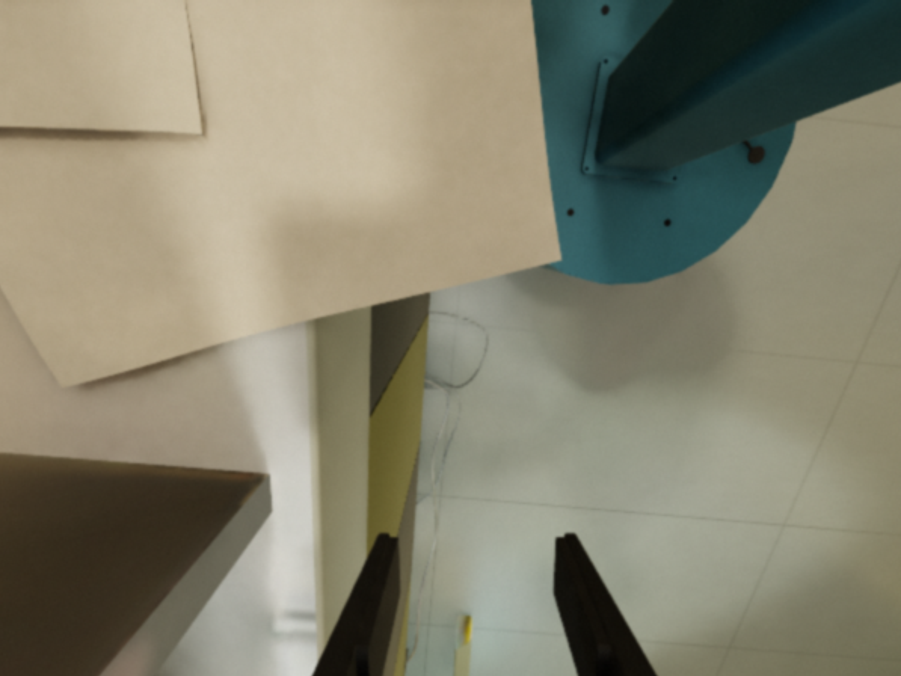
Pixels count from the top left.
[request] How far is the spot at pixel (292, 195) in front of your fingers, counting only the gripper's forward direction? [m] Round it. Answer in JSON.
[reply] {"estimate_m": 0.02}
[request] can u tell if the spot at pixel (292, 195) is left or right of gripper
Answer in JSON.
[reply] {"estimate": "left"}
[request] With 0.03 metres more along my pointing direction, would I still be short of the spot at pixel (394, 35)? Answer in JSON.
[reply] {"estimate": false}
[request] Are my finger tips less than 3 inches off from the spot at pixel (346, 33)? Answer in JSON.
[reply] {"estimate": false}
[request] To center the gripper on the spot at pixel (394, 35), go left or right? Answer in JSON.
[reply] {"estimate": "left"}
